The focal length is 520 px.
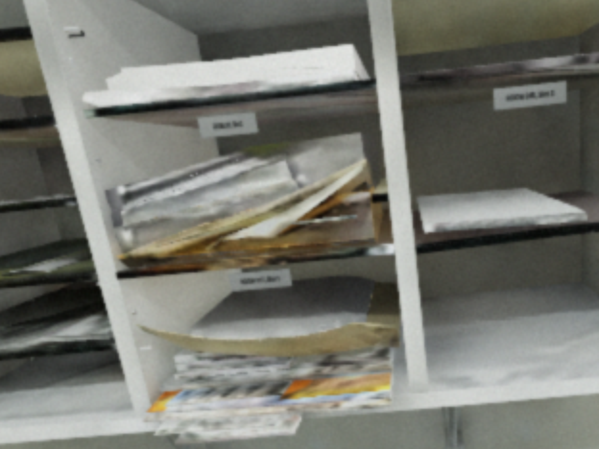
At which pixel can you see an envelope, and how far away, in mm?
(294,235), 437 mm

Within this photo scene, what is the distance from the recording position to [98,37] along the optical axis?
503 mm

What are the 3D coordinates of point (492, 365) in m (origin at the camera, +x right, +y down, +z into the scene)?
(0.186, 0.136, 0.459)

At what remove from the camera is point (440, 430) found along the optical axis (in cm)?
75.0

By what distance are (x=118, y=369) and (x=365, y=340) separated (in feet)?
1.060

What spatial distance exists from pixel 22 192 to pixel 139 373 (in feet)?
1.262

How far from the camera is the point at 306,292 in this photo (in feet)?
2.078

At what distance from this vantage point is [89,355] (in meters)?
0.693

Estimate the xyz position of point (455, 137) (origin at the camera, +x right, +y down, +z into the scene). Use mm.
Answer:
(211, -114, 680)

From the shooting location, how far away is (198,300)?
0.614 m

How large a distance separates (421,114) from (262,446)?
1.835ft

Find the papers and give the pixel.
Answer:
(62, 319)

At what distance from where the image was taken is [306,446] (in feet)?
2.617

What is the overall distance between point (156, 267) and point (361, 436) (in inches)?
19.05

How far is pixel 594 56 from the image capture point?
373mm

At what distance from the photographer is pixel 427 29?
0.541m
